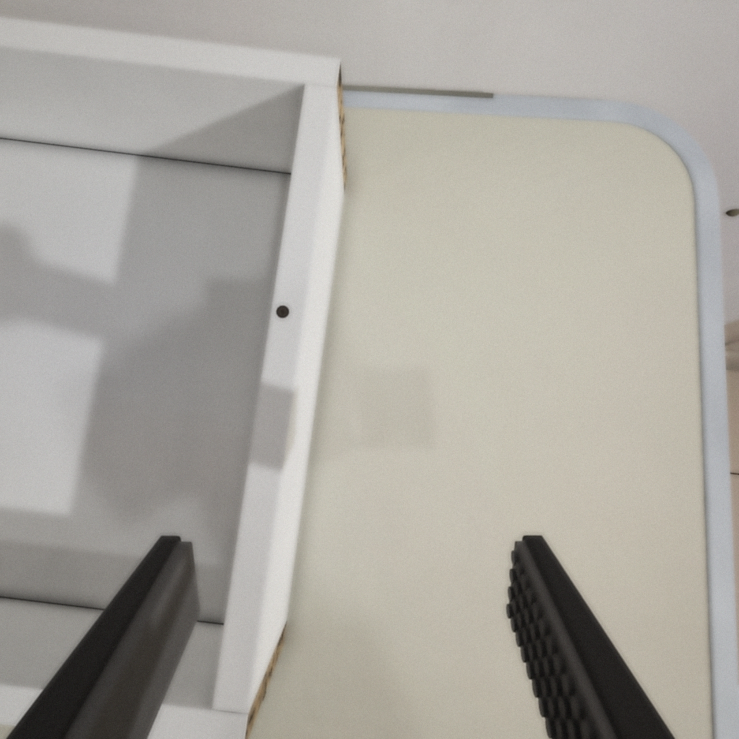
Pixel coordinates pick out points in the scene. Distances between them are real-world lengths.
The estimated distance from the spot at (x=278, y=630) to the spot at (x=541, y=675) is 13.4 centimeters.
From the lens, the spot at (x=527, y=564) is about 10.9 centimeters away.
When the spot at (x=119, y=672) and the spot at (x=278, y=630) are compared by distance to the camera, the closer is the spot at (x=119, y=672).
Of the spot at (x=112, y=56) and the spot at (x=151, y=292), the lower depth value goes to the spot at (x=112, y=56).
Between the spot at (x=541, y=675) and the spot at (x=112, y=473), the greater distance from the camera belongs to the spot at (x=112, y=473).
A string stretched from the spot at (x=527, y=564) to the spot at (x=151, y=292) would measure 19.6 centimeters.
A string stretched from the spot at (x=112, y=56) to the spot at (x=119, y=672) would measure 18.8 centimeters.
